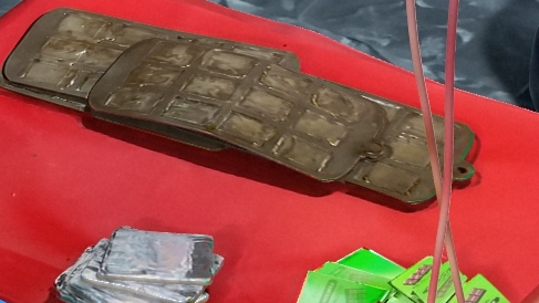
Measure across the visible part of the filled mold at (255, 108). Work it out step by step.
True size ≈ 21.8 cm
Edges: (111, 64), (385, 149)
Size in the image = √((385 − 111)² + (149 − 64)²) = 287 px
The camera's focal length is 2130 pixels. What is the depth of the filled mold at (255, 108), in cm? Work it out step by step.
Depth = focal length × true size / size in the image = 2130 × 21.8 / 287 = 161.8 cm
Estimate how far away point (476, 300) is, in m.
1.390
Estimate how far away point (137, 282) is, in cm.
139.1
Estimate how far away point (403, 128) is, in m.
1.552
